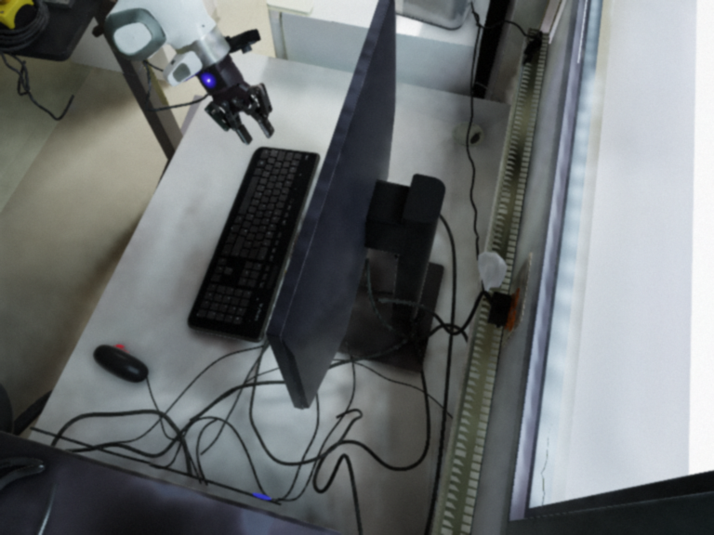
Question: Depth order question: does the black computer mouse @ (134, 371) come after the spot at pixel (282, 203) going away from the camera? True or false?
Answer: False

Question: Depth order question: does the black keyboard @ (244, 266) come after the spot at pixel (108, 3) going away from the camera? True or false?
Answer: False

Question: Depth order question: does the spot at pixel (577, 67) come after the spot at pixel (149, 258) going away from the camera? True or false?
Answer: False

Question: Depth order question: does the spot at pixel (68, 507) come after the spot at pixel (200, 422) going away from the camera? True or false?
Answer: False

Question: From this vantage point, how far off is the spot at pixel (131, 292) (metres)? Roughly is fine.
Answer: Roughly 1.16 meters

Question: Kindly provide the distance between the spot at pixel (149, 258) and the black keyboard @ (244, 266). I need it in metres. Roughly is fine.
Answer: Roughly 0.21 meters

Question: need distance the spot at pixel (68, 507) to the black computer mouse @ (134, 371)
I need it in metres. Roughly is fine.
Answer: Roughly 0.55 meters

